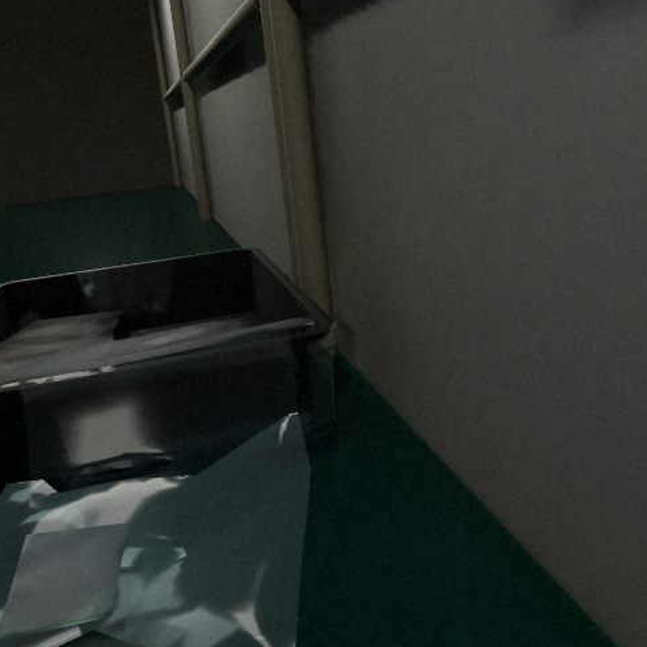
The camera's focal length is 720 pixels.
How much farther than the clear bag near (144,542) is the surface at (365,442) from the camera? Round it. 5 inches.
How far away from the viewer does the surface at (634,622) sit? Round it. 12 inches.
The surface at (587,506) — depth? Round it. 13 inches.
